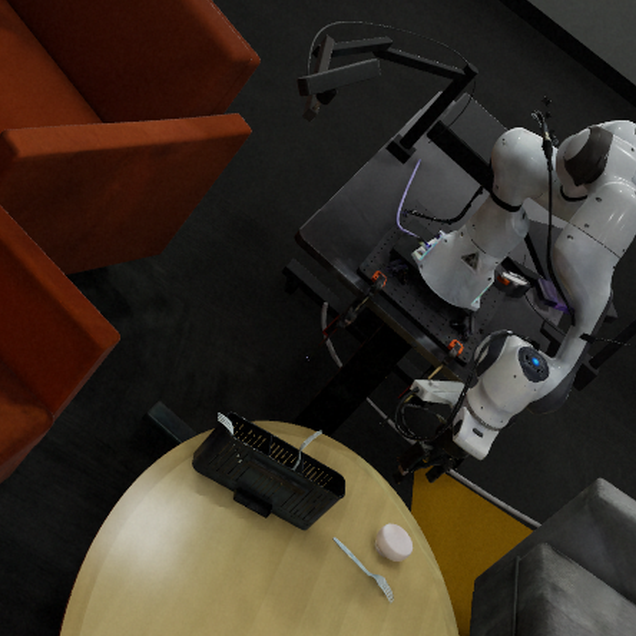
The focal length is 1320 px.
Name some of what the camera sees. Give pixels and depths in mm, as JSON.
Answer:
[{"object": "black utensil holder", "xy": [254, 474], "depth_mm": 2359}]

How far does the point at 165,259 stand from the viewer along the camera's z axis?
12.316ft

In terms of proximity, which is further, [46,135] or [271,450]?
[46,135]

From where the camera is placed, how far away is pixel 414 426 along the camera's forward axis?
13.042 ft

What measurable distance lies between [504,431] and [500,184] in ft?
5.685

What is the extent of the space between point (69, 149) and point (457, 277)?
846 mm

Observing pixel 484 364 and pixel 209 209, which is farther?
pixel 209 209

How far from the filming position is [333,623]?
232.1 cm

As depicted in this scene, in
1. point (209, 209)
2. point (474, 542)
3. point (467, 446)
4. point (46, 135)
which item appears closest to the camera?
point (467, 446)

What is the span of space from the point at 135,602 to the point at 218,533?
25.8 cm

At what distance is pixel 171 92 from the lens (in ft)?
10.113

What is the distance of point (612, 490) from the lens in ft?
10.246

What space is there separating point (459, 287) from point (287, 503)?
0.678 metres

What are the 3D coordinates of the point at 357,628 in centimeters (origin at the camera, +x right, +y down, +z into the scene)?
(7.0, 55.4, 235.3)

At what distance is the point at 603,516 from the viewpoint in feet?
10.209

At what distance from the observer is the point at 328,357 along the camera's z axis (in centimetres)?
393.7

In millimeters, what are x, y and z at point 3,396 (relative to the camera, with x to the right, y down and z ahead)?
(-563, 140, 2364)

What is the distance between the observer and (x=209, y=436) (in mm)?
2363
